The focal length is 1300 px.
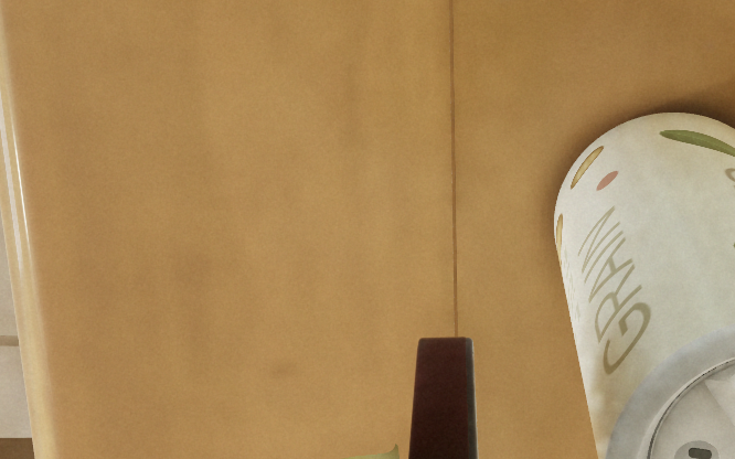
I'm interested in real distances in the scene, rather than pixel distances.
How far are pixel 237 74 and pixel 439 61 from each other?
1.41 inches

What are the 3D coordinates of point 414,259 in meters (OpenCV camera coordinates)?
(0.009, 0.006, 0.240)

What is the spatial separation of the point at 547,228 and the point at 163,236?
0.071m

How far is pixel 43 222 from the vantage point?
242 millimetres

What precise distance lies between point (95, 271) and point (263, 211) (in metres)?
0.035

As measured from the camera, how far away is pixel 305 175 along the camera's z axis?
0.773 feet

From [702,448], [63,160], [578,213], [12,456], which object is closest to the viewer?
[702,448]

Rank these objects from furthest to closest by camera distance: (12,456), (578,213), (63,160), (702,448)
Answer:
(12,456) → (63,160) → (578,213) → (702,448)

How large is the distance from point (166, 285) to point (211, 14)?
0.172 ft

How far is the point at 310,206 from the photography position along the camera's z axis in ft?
0.779

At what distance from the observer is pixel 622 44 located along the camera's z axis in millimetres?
223

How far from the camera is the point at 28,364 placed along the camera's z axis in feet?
0.838

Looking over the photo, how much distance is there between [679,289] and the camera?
15.7cm

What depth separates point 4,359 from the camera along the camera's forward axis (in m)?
1.241

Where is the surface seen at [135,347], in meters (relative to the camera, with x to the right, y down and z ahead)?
(-0.045, 0.023, 0.250)

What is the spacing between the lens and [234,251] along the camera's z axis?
242mm

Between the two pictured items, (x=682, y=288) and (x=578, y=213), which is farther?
(x=578, y=213)

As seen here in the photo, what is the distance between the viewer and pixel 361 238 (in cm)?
23.9

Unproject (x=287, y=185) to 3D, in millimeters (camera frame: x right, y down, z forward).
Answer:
(-15, -8, 236)

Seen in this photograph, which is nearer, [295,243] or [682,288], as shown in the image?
[682,288]

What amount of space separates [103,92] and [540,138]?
0.079 meters

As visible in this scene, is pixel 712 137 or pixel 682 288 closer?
pixel 682 288

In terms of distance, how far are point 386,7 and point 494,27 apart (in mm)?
19
